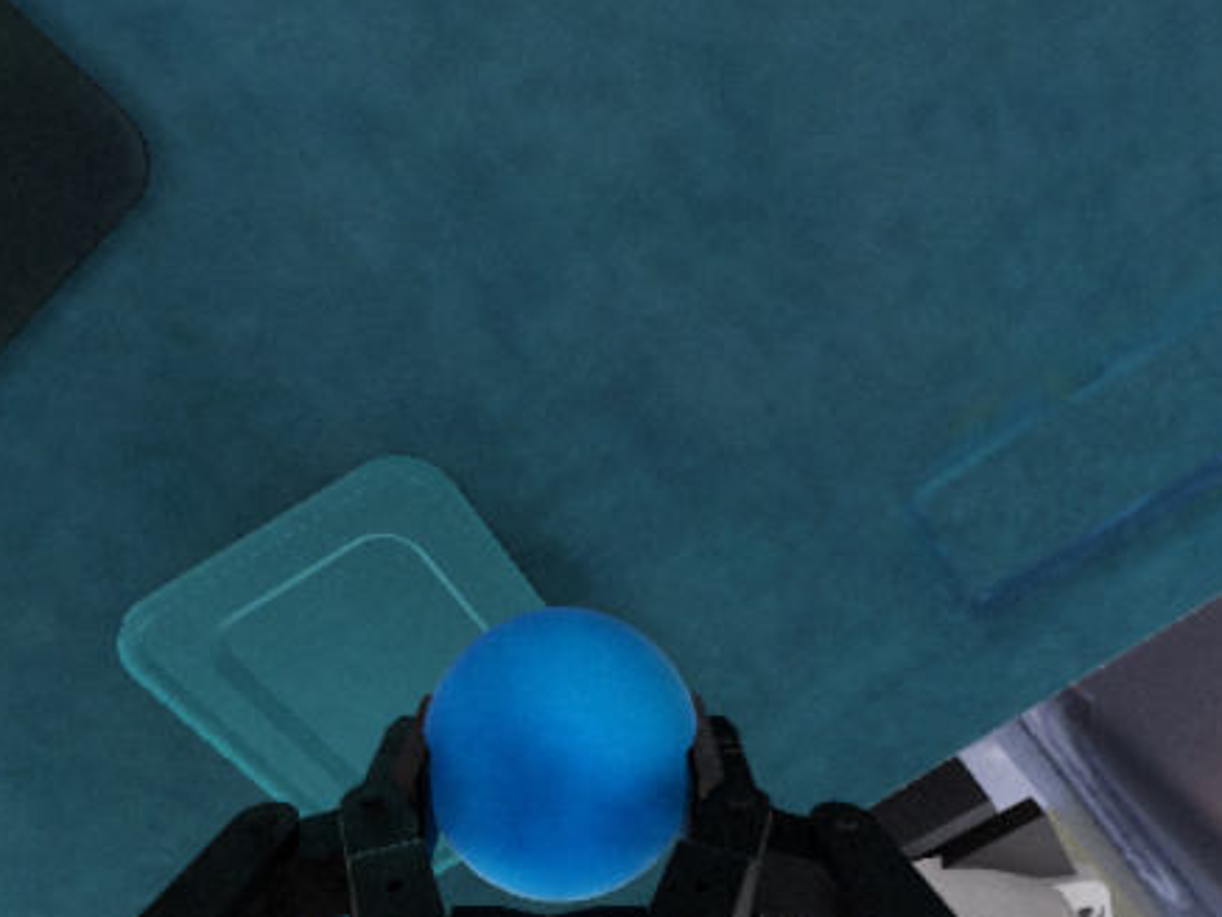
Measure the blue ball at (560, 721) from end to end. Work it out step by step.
Physical size ≈ 5.8 cm
Edge pixels: (560, 606), (560, 900)
Size in pixels = 900 − 606 = 294 px
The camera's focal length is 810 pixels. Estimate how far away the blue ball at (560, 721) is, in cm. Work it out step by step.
Depth = focal length × physical size / size in pixels = 810 × 5.8 / 294 = 16.0 cm
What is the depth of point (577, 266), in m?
0.226
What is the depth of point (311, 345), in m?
0.225
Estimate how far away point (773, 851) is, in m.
0.145
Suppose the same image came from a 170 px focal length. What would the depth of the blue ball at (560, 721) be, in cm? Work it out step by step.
Depth = focal length × physical size / size in pixels = 170 × 5.8 / 294 = 3.4 cm
